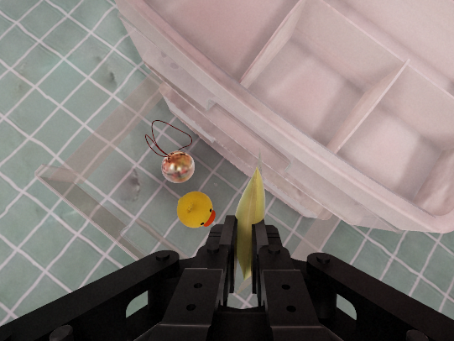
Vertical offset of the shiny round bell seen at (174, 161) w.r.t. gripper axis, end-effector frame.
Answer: Up 2.3 cm.
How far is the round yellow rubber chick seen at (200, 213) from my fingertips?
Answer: About 9.5 cm.
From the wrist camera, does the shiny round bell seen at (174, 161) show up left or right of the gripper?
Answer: Left.
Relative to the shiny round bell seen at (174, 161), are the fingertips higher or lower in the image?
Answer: Lower.
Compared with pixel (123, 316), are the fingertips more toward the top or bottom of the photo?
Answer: Top.
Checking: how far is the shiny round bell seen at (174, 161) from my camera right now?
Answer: About 24.6 cm.
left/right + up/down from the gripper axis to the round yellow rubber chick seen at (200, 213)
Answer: Left 3.7 cm; down 1.9 cm.
